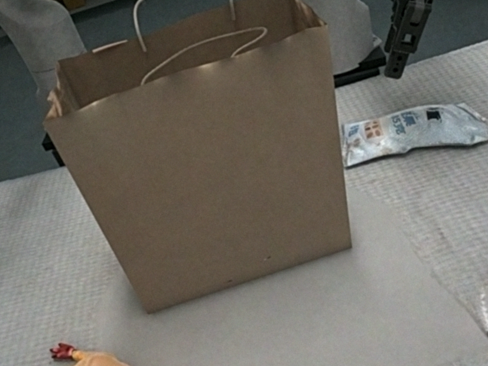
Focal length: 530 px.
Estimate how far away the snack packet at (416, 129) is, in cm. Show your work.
True size: about 19.7 cm
Edges: (345, 142), (486, 118)
Apparent size = sqrt((486 - 345)^2 + (142 - 118)^2) = 143 px
Depth = focal length * true size / apparent size = 530 * 19.7 / 143 = 73.0 cm
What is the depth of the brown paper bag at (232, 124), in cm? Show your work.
True size: about 26.7 cm
Edges: (72, 177), (334, 91)
Apparent size = sqrt((334 - 72)^2 + (177 - 91)^2) = 276 px
Depth = focal length * true size / apparent size = 530 * 26.7 / 276 = 51.3 cm
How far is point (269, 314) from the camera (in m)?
0.59
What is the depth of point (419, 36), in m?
0.59
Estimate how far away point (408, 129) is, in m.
0.75
